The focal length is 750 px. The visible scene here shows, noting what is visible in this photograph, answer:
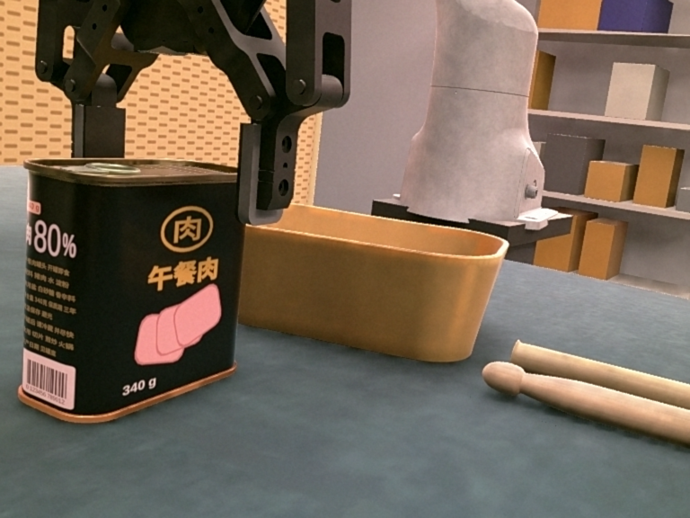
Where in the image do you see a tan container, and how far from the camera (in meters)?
[322, 290], 0.389 meters

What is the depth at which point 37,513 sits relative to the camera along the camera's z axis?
0.215 m

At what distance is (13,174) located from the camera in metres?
0.910

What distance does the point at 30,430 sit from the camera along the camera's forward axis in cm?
26.5

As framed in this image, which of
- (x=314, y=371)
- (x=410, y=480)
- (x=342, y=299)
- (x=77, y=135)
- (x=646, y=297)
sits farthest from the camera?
(x=646, y=297)

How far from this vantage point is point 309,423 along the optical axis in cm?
29.6

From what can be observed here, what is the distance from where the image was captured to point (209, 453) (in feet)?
0.860

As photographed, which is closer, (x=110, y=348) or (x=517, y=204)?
(x=110, y=348)

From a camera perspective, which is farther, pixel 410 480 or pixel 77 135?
pixel 77 135

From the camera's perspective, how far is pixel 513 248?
846 millimetres

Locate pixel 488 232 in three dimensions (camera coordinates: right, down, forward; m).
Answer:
(0.151, -0.028, 0.797)

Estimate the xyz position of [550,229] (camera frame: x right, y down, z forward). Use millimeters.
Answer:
(241, -34, 887)

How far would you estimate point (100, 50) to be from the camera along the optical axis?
0.301 meters

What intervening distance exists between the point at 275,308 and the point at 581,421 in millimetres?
164

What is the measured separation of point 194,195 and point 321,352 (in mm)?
122

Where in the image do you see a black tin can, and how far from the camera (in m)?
[119,240], 0.266 m

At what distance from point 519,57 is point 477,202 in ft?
0.523

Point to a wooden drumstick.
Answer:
(517,382)

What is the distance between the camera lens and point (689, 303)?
0.597 m

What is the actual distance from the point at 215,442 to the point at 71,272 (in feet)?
0.259
